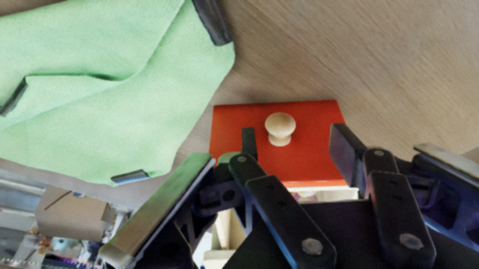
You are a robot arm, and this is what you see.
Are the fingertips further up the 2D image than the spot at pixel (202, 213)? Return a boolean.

True.

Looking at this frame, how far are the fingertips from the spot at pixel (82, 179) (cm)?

Approximately 29.2cm.

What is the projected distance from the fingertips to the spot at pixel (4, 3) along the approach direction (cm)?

Roughly 5.9cm ahead of the tips.

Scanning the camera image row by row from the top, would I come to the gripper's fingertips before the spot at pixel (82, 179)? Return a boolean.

True.

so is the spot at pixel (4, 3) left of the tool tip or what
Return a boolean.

True

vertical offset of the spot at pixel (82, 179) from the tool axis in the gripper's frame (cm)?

The TCP, moving up or down in the gripper's frame to center on the spot at pixel (82, 179), needs to go 12.2cm down.

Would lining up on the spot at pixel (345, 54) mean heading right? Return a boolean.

True

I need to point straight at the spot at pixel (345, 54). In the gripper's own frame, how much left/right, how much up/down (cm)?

It's 5.3cm to the right and 3.9cm up in the gripper's frame.

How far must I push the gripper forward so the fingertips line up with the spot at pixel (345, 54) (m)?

It's 0.073m.

